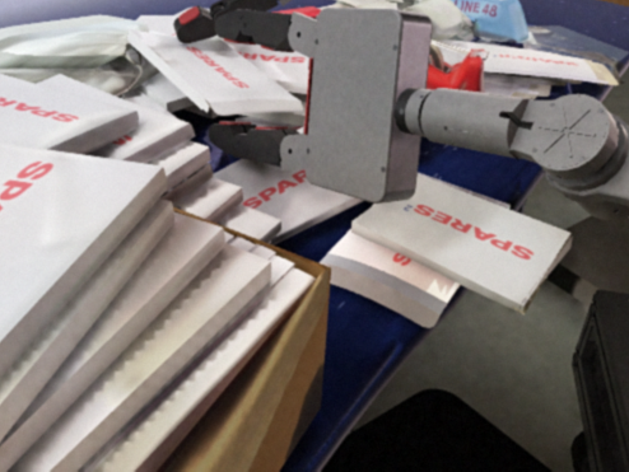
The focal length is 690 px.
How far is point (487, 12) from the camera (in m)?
1.34
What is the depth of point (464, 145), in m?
0.57
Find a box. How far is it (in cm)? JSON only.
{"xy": [150, 373], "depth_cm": 37.4}
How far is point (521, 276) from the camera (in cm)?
68.4
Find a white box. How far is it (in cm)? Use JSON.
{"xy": [220, 83], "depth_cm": 84.3}
